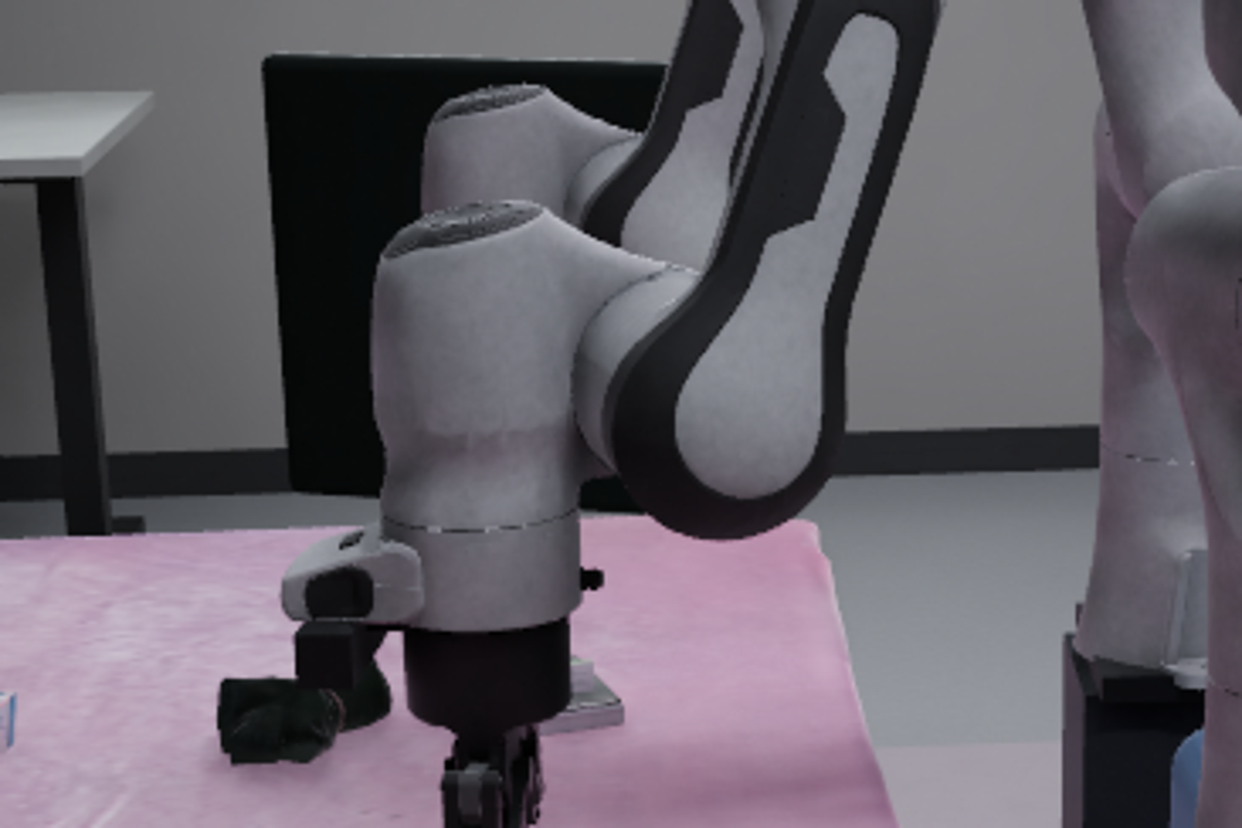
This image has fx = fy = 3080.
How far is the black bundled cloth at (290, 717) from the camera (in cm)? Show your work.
True size ≈ 11.6 cm
Edge pixels: (217, 727), (393, 704)
Size in the image = sqrt((393 - 217)^2 + (727 - 704)^2) = 177 px
Depth = focal length * true size / size in the image = 3080 * 11.6 / 177 = 201.9 cm
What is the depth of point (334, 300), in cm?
310.6
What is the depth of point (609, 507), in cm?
309.3
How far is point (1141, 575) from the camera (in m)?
2.000
